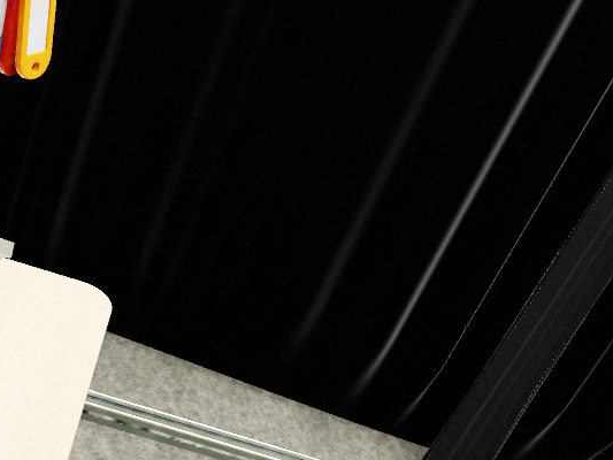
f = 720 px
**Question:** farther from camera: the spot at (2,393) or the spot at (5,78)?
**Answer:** The spot at (5,78)

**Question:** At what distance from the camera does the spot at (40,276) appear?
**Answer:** Approximately 50 centimetres

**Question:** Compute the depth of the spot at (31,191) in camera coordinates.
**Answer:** Approximately 135 centimetres

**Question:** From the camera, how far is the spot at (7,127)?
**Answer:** Approximately 130 centimetres

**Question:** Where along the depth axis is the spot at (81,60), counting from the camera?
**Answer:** Approximately 129 centimetres

